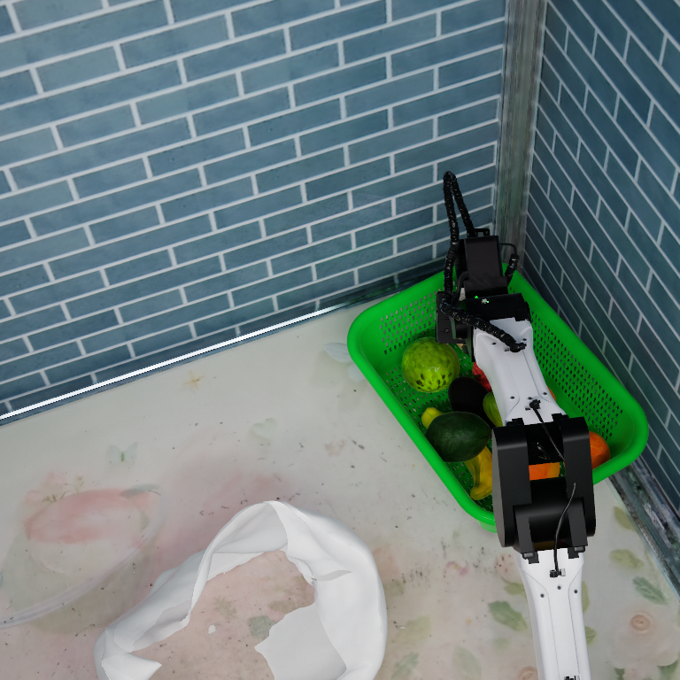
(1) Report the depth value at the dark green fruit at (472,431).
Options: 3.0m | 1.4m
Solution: 1.4m
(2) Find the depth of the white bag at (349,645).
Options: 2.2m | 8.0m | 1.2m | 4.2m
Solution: 1.2m
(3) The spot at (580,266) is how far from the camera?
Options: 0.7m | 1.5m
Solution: 1.5m
